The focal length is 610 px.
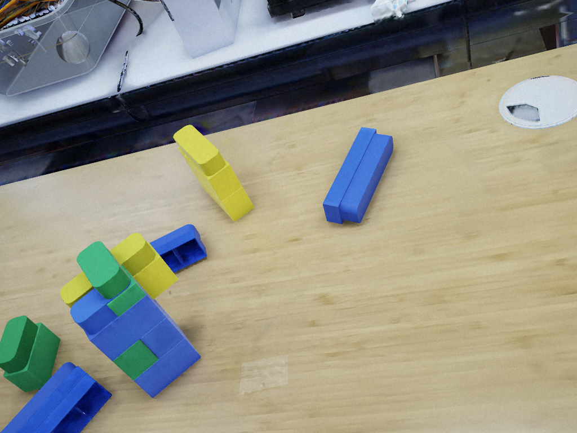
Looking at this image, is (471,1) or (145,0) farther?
(145,0)

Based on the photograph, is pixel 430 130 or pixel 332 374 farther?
pixel 430 130

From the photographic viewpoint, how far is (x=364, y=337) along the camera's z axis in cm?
57.4

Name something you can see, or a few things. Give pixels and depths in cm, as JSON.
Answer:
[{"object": "yellow block", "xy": [198, 147], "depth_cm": 71.5}, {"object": "blue block", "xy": [161, 340], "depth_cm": 58.6}, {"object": "green block", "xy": [141, 362], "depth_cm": 58.4}]

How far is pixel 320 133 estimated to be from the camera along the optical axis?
81.0cm

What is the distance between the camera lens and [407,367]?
0.538 meters

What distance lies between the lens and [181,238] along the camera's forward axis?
2.348 feet

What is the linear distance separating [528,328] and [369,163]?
0.259 metres

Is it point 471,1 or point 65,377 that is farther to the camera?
point 471,1

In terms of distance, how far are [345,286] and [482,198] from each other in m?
0.172

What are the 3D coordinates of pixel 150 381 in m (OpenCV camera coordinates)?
(-0.138, 0.164, 0.602)

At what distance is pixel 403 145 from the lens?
2.415 feet

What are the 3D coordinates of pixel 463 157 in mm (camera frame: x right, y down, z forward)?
(199, -67, 687)

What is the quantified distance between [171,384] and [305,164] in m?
0.319

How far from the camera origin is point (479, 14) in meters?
0.847

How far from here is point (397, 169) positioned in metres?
0.711

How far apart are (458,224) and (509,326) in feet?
0.429

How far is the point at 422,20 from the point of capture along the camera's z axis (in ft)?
2.817
